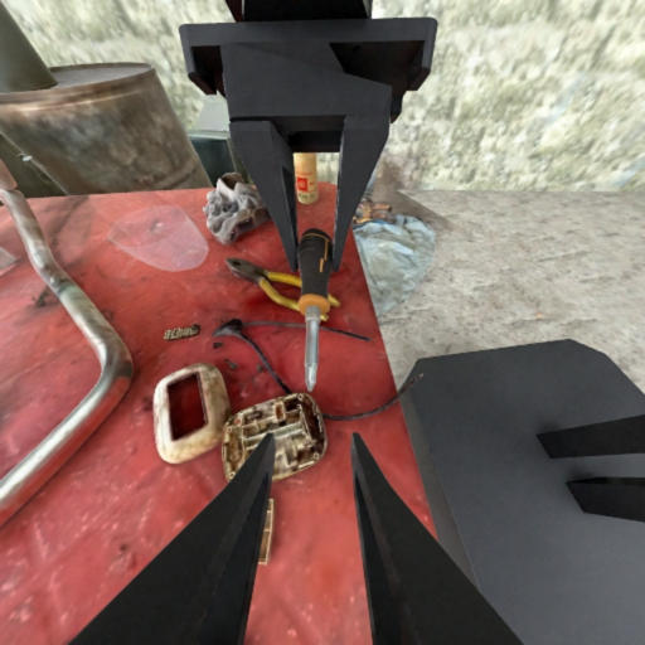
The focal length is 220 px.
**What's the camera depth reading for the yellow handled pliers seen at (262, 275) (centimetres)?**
29.6

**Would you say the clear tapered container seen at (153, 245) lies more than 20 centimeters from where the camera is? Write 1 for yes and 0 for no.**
1

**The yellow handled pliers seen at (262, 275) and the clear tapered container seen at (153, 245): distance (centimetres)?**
12.6

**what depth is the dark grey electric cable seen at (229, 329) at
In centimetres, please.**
25.2

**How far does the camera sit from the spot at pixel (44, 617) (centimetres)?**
13.9

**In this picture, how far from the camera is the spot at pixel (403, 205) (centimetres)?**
160.9

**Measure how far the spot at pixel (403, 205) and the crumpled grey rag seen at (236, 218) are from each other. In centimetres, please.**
162.6

